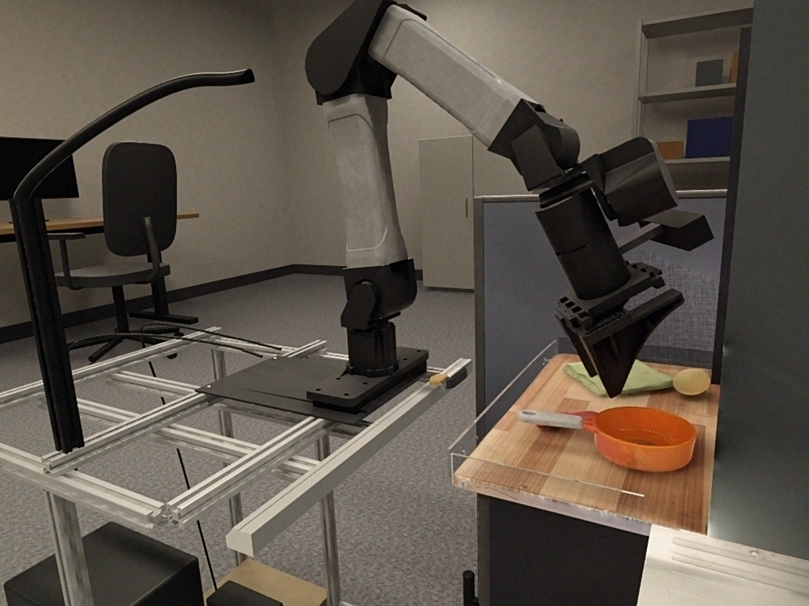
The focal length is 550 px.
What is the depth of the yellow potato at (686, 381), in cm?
60.9
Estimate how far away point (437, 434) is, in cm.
191.1
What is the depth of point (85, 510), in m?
1.533
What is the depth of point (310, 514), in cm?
146.9
